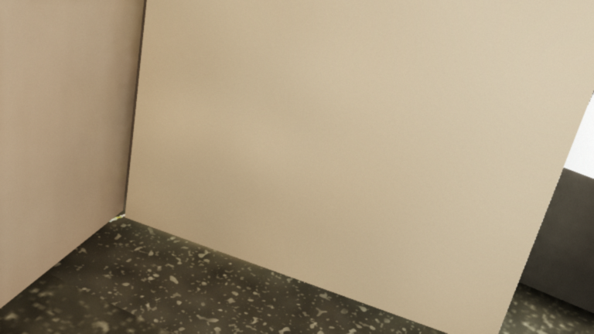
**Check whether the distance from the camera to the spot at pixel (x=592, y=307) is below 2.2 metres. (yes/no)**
yes

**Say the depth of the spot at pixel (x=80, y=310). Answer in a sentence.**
The spot at pixel (x=80, y=310) sits 1.25 metres from the camera.

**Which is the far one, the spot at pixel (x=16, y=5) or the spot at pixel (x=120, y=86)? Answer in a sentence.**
Out of the spot at pixel (x=16, y=5) and the spot at pixel (x=120, y=86), the one further from the camera is the spot at pixel (x=120, y=86).

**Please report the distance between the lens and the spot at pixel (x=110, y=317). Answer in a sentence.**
The image puts the spot at pixel (x=110, y=317) at a depth of 1.25 metres.

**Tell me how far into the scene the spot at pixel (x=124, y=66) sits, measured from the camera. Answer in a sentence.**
From the lens, the spot at pixel (x=124, y=66) is about 1.29 metres away.

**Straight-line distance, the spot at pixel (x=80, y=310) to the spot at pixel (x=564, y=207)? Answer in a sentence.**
The spot at pixel (x=80, y=310) and the spot at pixel (x=564, y=207) sit about 0.69 metres from each other.

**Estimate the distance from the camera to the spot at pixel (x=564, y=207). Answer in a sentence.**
The distance between the lens and the spot at pixel (x=564, y=207) is 1.35 metres.

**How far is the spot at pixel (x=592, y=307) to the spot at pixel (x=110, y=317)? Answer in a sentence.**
A string stretched from the spot at pixel (x=592, y=307) to the spot at pixel (x=110, y=317) would measure 0.70 metres.

